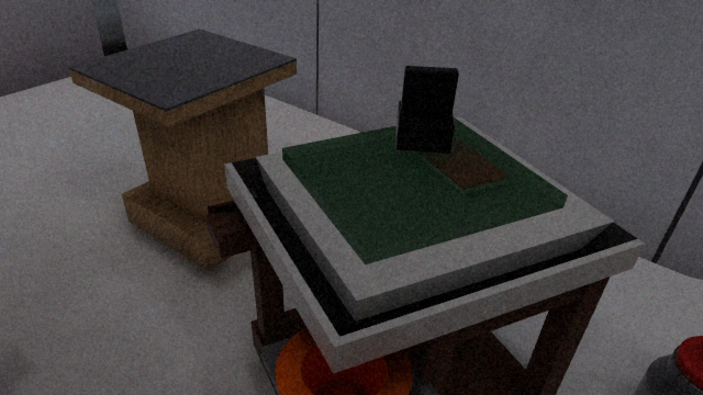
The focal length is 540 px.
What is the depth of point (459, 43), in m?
0.496
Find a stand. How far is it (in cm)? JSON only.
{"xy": [535, 270], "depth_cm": 23.1}
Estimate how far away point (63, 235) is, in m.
0.461
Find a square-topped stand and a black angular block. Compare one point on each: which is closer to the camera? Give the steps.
Square-topped stand: at (208, 74), depth ≈ 37.3 cm
Black angular block: at (432, 87), depth ≈ 26.2 cm
Compare the depths: 26.2 < 37.3
Answer: black angular block
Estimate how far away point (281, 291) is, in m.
0.319
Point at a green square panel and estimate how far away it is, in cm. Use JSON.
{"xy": [417, 189], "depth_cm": 24.7}
